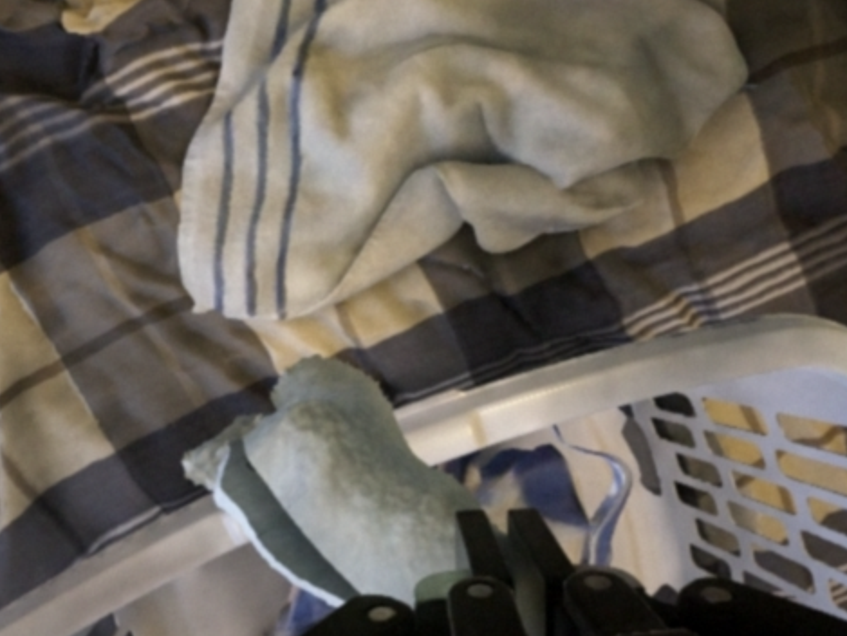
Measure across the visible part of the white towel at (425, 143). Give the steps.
Real span ≈ 34.6 cm
Edge pixels: (190, 143), (691, 143)
Span in the image = 691 - 190 = 501 px
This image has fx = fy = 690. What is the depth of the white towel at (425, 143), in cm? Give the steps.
Depth = focal length × real span / span in the image = 690 × 34.6 / 501 = 47.7 cm
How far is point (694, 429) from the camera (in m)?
0.53
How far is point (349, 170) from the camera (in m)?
0.47
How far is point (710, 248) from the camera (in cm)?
56.2
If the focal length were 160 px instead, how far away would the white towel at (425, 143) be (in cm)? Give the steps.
Depth = focal length × real span / span in the image = 160 × 34.6 / 501 = 11.0 cm
